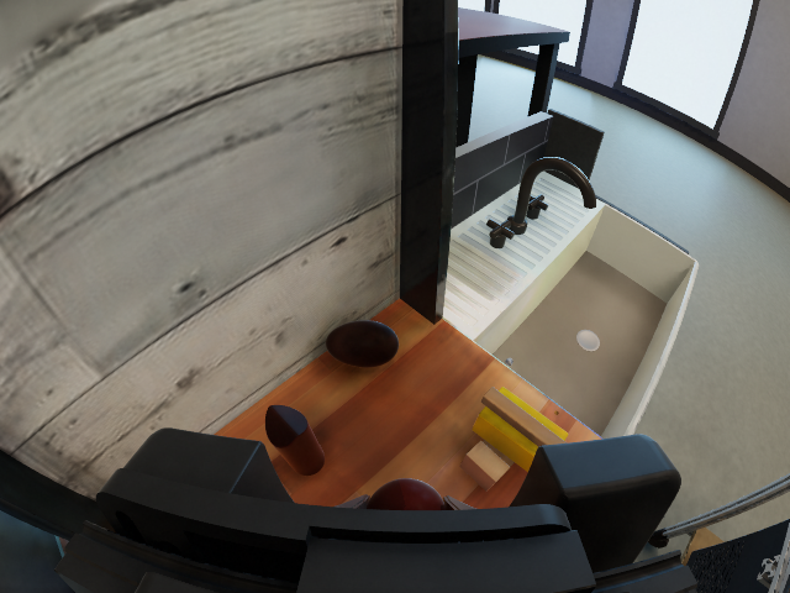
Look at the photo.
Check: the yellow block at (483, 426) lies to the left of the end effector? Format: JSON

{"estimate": false}

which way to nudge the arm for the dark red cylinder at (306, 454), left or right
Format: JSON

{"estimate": "left"}

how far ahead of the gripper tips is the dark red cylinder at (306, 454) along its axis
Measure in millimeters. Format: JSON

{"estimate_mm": 68}

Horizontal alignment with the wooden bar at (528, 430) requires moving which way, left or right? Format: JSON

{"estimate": "right"}

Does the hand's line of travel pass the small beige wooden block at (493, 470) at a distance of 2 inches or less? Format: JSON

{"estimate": false}

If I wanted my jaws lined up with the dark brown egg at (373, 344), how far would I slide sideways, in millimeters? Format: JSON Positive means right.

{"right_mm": -28}

